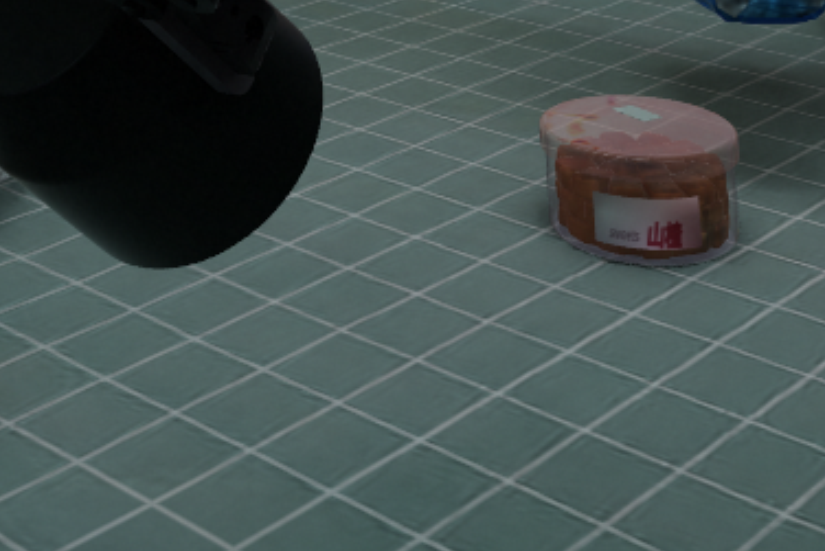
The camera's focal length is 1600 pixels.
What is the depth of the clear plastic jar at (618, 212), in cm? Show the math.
Real size ≈ 8.4 cm
Opposite edges: (548, 208), (739, 219)
Size in the image = √((739 − 548)² + (219 − 208)²) = 191 px
Distance from the camera = focal length × real size / size in the image = 1600 × 8.4 / 191 = 70.4 cm
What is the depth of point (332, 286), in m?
0.691
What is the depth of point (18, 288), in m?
0.692
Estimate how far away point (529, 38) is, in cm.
102.4
